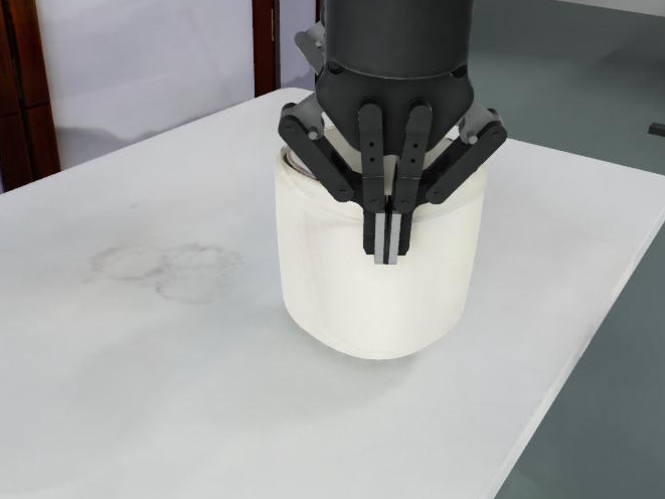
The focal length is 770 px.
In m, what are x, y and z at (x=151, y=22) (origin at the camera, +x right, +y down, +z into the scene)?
(-0.270, -0.339, 1.160)

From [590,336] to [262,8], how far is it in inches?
34.95

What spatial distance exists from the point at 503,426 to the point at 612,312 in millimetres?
1714

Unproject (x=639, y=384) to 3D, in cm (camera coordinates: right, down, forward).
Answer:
(74.7, 33.0, 182.4)

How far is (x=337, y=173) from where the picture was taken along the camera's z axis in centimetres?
42.2

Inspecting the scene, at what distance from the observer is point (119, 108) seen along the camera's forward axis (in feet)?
3.834

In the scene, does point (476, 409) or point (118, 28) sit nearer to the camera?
point (476, 409)

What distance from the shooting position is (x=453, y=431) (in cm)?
51.9

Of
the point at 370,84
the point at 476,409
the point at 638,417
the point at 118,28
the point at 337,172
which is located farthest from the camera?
the point at 638,417

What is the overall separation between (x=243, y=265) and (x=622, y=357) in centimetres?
148.5

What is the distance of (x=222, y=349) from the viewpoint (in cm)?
59.7

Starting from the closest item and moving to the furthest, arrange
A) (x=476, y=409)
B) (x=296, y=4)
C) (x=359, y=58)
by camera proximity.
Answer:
(x=359, y=58) → (x=476, y=409) → (x=296, y=4)

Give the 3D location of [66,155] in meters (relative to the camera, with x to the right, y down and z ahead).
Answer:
(-0.381, -0.136, 1.129)

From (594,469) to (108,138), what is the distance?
1.158 m

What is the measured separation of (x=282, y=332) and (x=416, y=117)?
27.4 cm

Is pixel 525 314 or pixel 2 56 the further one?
pixel 2 56

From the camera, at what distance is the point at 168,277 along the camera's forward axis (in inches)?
27.14

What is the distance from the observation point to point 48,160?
1099 millimetres

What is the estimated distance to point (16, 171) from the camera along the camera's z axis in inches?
42.10

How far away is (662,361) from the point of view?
1906 mm

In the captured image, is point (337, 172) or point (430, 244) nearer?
point (337, 172)

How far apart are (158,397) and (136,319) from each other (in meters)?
0.103

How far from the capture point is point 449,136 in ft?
3.347
